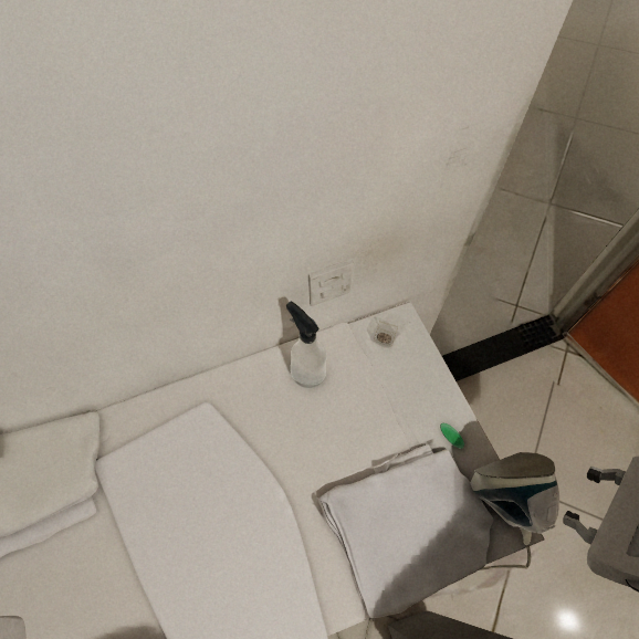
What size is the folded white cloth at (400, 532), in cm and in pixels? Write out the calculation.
Real size ≈ 27.5 cm
Edges: (348, 559), (477, 495)
Size in the image = √((477 - 348)² + (559 - 495)²) = 144 px
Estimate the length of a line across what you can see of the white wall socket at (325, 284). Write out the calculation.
Real size ≈ 8.8 cm
Edges: (308, 290), (351, 276)
Size in the image = √((351 - 308)² + (290 - 276)²) = 45 px
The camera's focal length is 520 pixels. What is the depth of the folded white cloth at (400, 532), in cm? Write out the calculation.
Distance from the camera = focal length × real size / size in the image = 520 × 27.5 / 144 = 99.3 cm
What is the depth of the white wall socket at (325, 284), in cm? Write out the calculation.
Distance from the camera = focal length × real size / size in the image = 520 × 8.8 / 45 = 101.7 cm
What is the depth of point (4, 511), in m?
0.98
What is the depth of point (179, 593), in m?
0.95
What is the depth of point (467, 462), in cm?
104.2
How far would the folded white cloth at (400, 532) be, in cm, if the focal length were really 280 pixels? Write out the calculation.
Distance from the camera = focal length × real size / size in the image = 280 × 27.5 / 144 = 53.5 cm
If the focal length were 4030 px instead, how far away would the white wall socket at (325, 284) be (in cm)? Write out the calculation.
Distance from the camera = focal length × real size / size in the image = 4030 × 8.8 / 45 = 788.1 cm
